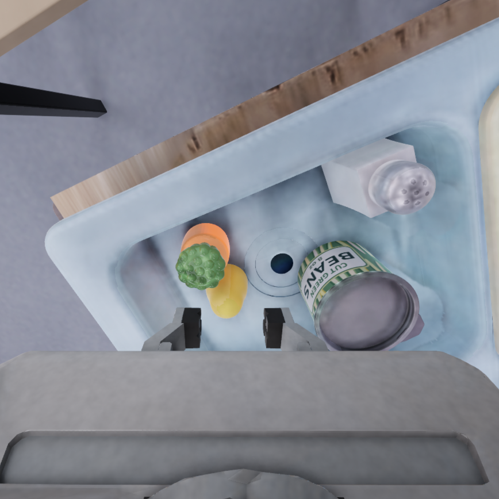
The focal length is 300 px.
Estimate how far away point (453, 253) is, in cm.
19.5
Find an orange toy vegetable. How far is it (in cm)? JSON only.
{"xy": [204, 245], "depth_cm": 18.7}
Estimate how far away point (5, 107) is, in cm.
46.4
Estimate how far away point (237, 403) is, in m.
0.105
